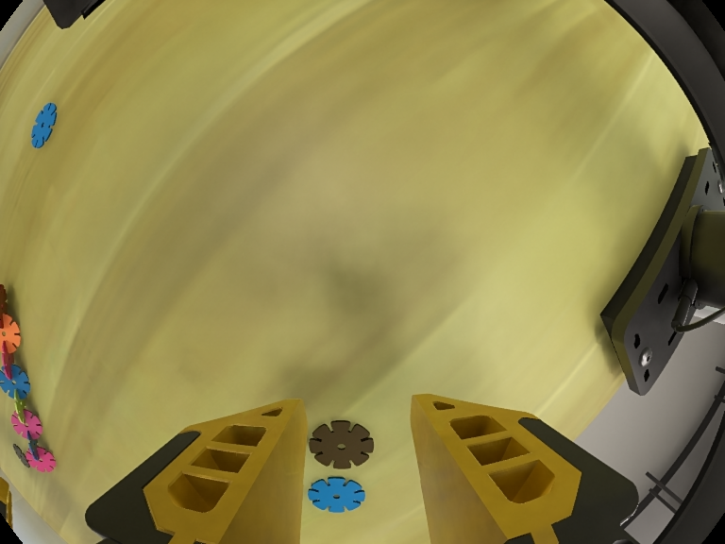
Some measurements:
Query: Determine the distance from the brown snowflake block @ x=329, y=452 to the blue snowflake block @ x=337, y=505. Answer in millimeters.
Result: 46 millimeters
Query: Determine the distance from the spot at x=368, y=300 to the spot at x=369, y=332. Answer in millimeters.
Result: 14 millimeters
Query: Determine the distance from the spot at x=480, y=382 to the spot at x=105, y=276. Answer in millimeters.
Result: 205 millimeters
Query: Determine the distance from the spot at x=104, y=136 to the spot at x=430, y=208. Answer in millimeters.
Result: 179 millimeters
